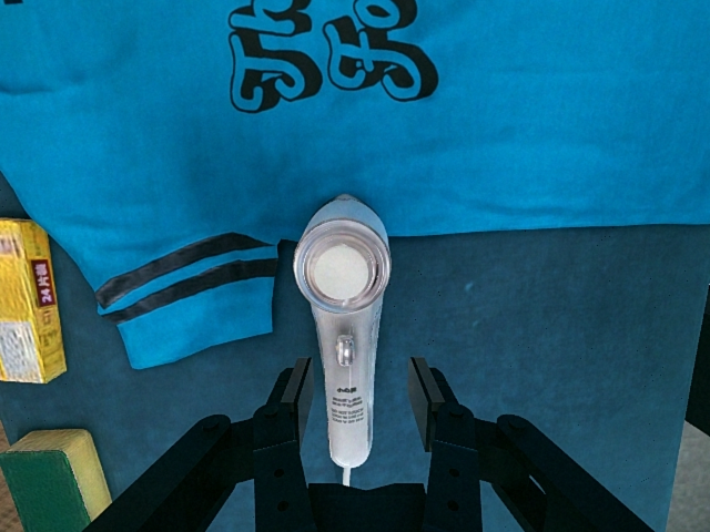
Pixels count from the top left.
### At what distance from the camera does the white steamer at [341, 358] appear? Answer in cm.
~18.8 cm

### Verify: the spot at pixel [225, 368] has smaller depth from the camera than the spot at pixel [283, 114].
no

### How far into the scene is the spot at pixel [335, 162], counting from the camera? Answer in cm.
~25.3 cm

### I need to know: is the spot at pixel [443, 11] nearer the camera than the spot at pixel [383, 510] is?
no

### Measure how far the white steamer at [341, 358] and the spot at pixel [443, 11] are from each other. Answer in cm.
~26.5 cm

